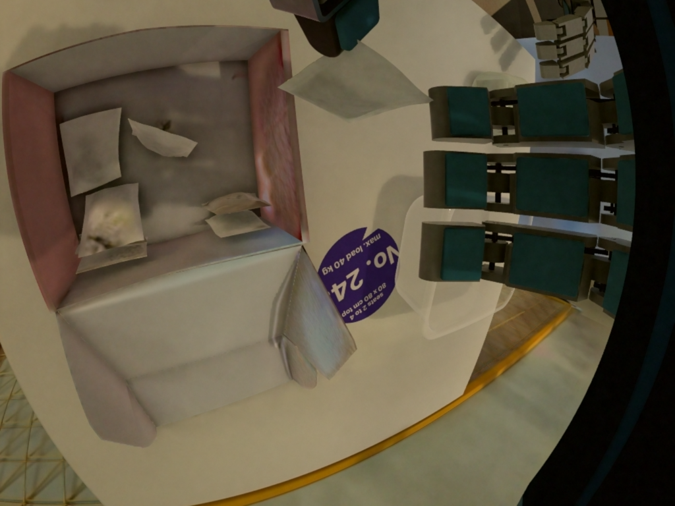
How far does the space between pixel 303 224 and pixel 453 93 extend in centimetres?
12.2

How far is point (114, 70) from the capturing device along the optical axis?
0.144 m

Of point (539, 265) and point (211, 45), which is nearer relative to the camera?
point (539, 265)

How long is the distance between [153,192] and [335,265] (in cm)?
19.7

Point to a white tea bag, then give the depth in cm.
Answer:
(374,79), 10.9 cm

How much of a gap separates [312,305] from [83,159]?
20.9 centimetres

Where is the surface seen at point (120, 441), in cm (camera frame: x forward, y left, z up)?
(13.8, 14.7, -12.8)

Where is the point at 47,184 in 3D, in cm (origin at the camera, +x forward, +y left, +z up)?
(13.1, 19.4, 4.6)

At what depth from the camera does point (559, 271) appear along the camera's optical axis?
0.096 meters

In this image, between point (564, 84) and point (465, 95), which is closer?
point (564, 84)

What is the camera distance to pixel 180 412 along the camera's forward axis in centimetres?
27.1

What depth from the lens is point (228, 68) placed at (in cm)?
20.2

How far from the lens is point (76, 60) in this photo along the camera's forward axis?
102 millimetres

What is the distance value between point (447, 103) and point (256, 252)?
0.139 meters

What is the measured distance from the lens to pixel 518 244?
10.9 centimetres

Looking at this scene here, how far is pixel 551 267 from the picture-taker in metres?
0.099

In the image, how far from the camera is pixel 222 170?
0.753ft
